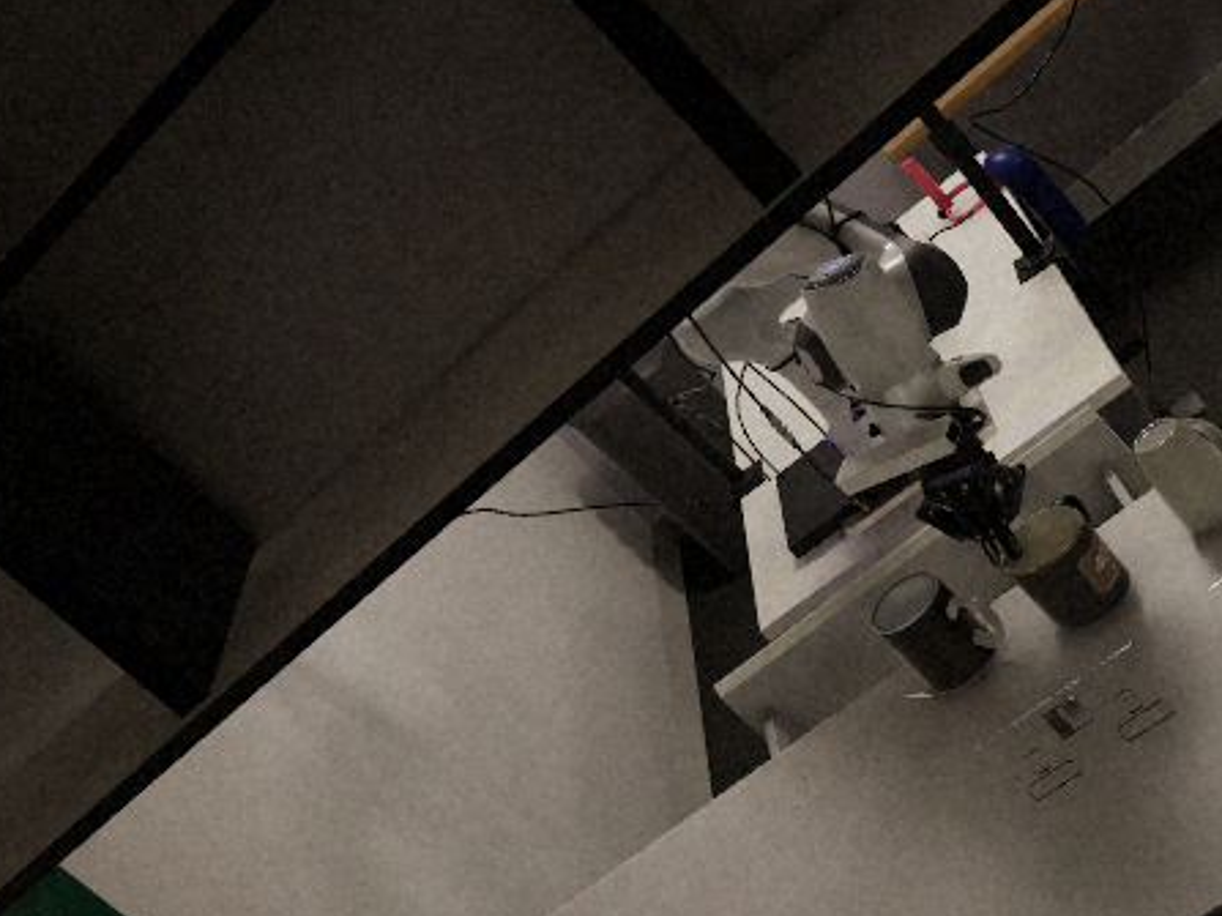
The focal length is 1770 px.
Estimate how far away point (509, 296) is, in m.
1.489
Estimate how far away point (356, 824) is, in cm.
273.2
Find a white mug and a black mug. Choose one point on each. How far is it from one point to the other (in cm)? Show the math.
White mug: at (1171, 463), depth ≈ 169.5 cm
Black mug: at (1062, 561), depth ≈ 172.4 cm
Difference across the image ≈ 13.2 cm
Depth difference = 172.4 - 169.5 = 2.9 cm
Straight-line distance = sqrt(difference across the image^2 + depth difference^2) = sqrt(13.2^2 + 2.9^2) = 13.5 cm
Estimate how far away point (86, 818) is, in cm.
146.3
